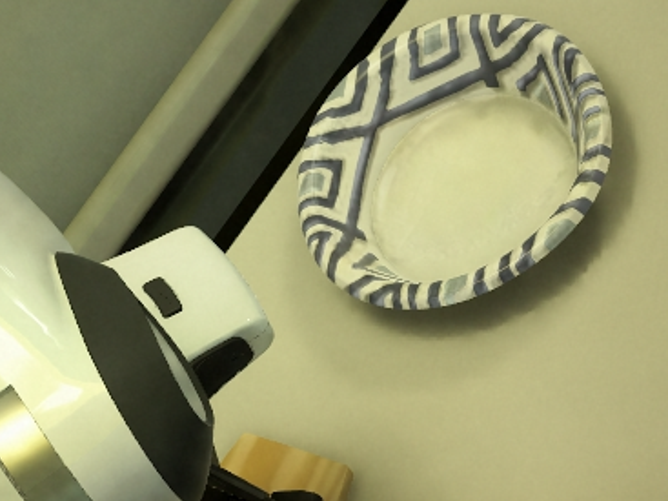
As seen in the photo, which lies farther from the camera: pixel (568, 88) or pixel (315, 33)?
Pixel (315, 33).
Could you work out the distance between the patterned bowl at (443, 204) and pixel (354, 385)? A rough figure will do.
0.1 m.
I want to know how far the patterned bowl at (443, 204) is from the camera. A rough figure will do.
2.1 m.
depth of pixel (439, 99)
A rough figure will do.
2.1 m.
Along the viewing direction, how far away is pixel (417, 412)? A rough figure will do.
2.1 m.
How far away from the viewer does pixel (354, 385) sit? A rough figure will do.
2.1 m.
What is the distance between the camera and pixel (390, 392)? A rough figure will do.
2.1 m.
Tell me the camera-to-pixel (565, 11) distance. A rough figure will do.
2.1 m.
